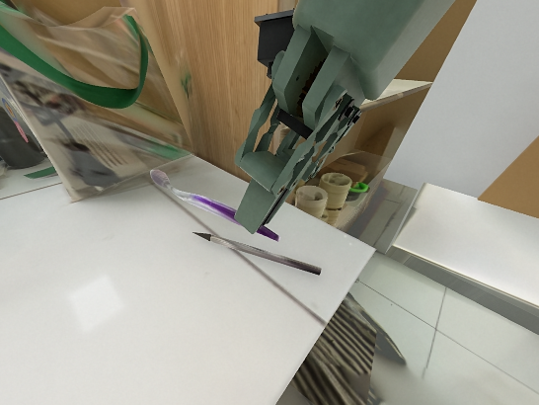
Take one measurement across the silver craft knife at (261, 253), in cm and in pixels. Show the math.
Physical span: about 14.1 cm
Endpoints: (192, 232), (320, 271)
Span in pixels = sqrt((320 - 192)^2 + (271 - 232)^2) = 134 px
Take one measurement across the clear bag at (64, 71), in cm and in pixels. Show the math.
Physical span: about 15.8 cm
Endpoints: (5, 96), (147, 37)
Span in pixels = sqrt((147 - 5)^2 + (96 - 37)^2) = 154 px
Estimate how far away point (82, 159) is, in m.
0.24
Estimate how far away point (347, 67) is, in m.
0.07
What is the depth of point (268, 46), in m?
0.10
